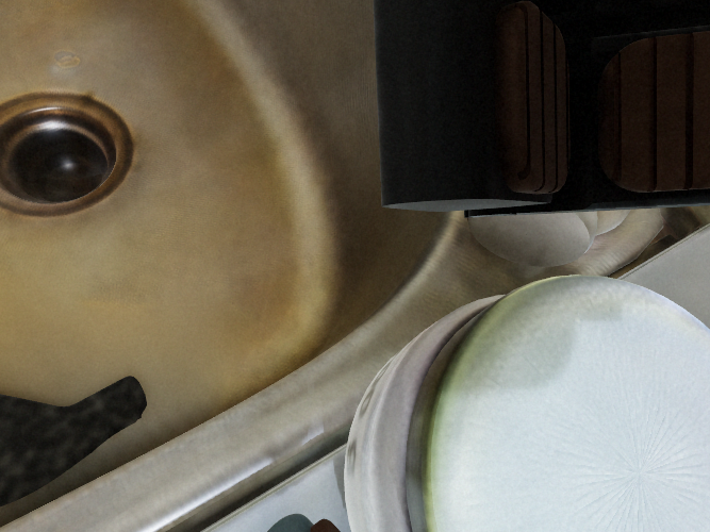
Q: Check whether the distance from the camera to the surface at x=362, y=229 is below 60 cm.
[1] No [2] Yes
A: [2]
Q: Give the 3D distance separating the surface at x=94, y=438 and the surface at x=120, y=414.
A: 1.9 cm
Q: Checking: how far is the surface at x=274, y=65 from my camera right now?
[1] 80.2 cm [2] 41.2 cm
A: [2]
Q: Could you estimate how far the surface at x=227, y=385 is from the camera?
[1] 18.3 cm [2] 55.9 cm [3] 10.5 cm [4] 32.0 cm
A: [4]
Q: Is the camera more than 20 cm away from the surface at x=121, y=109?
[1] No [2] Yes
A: [2]
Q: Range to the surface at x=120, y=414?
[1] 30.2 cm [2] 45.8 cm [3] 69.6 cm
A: [1]
